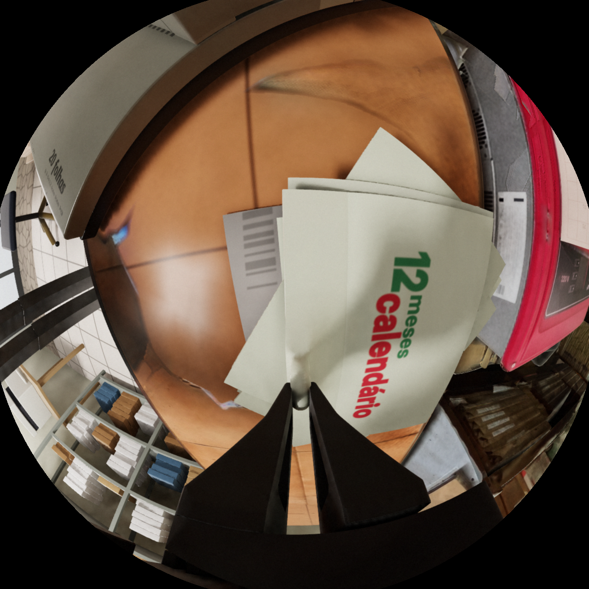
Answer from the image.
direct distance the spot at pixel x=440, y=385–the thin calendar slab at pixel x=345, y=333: 11.6 centimeters.
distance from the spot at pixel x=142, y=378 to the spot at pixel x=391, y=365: 28.5 centimeters.
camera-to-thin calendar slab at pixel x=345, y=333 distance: 11.5 centimeters.
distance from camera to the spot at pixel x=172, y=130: 11.5 centimeters.
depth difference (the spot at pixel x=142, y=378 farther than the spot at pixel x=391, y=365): 8.2 centimeters.
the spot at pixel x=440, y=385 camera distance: 14.0 centimeters.
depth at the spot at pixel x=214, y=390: 20.9 centimeters.
